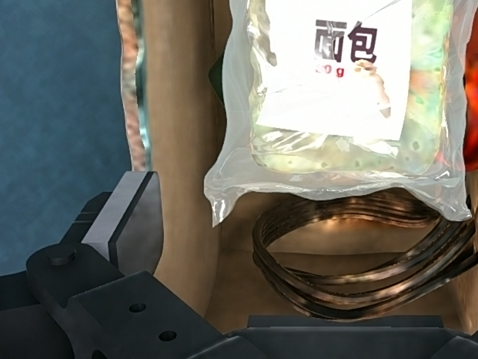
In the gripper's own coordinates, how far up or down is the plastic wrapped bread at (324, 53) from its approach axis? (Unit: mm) 17 mm up.
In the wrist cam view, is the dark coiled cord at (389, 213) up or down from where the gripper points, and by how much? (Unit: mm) 104 mm down.
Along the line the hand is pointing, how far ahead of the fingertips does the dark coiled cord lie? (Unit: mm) 198 mm.
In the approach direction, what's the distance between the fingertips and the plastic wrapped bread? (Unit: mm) 75 mm.
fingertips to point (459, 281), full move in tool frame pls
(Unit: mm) 61 mm to the right, 116 mm down and 149 mm forward.
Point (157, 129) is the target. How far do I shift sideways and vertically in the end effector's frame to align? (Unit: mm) 62 mm to the left and 10 mm down.
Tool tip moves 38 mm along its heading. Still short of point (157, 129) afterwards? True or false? True.
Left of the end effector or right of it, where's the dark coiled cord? Right.
